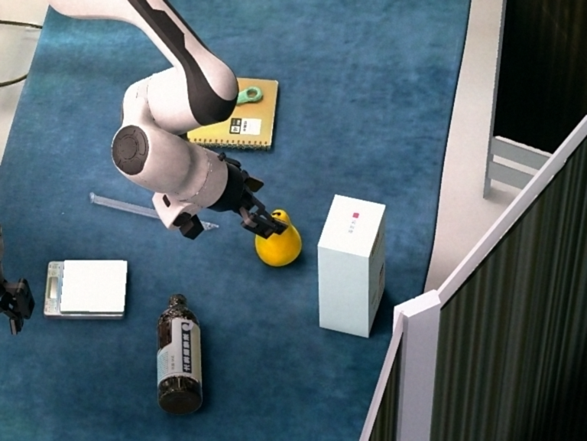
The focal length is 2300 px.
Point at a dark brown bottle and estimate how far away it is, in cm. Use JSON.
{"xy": [185, 339], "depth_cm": 345.7}
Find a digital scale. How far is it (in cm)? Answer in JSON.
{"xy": [76, 292], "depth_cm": 357.1}
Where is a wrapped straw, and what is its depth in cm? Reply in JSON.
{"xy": [139, 211], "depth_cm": 368.2}
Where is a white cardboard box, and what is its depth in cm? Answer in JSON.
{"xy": [356, 243], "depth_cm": 338.6}
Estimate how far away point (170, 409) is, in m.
3.433
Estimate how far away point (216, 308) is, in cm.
357.2
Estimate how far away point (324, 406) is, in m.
3.458
